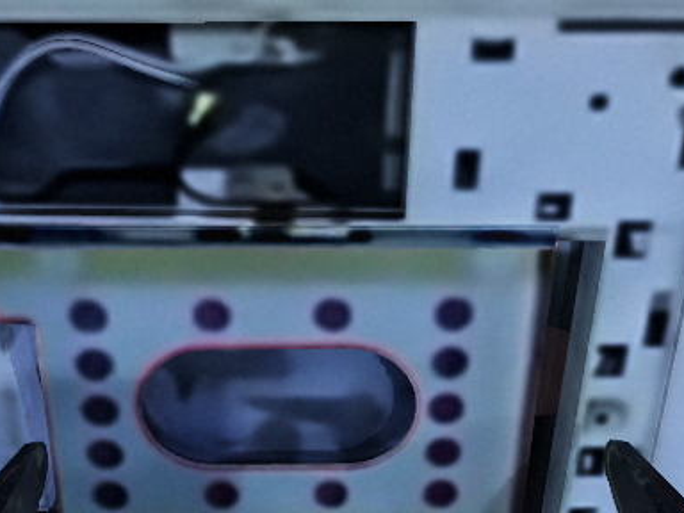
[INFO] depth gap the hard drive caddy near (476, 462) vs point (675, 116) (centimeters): 2.5
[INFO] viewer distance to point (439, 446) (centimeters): 16.1
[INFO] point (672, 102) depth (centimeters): 13.7
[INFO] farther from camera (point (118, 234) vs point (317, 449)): point (317, 449)
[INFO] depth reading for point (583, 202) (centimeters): 14.3
